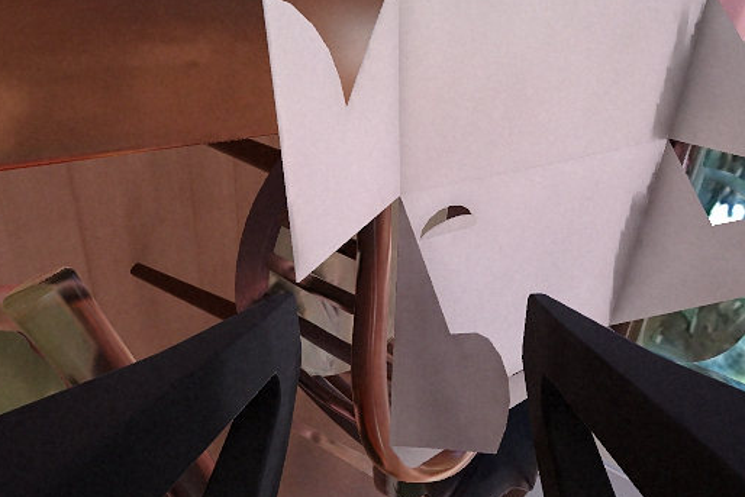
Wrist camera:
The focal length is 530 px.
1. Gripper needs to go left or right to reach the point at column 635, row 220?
right
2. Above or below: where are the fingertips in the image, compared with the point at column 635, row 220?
below
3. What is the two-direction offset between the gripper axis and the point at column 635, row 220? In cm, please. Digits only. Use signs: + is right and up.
[11.4, -6.3]
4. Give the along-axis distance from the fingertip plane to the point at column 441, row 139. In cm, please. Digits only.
9.5
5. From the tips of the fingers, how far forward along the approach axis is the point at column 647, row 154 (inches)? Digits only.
6.6
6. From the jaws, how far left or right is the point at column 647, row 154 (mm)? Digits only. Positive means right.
111
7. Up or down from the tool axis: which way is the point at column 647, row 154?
down
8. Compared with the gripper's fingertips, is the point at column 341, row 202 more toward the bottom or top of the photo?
top
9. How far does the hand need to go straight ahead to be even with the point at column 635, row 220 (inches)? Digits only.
6.8
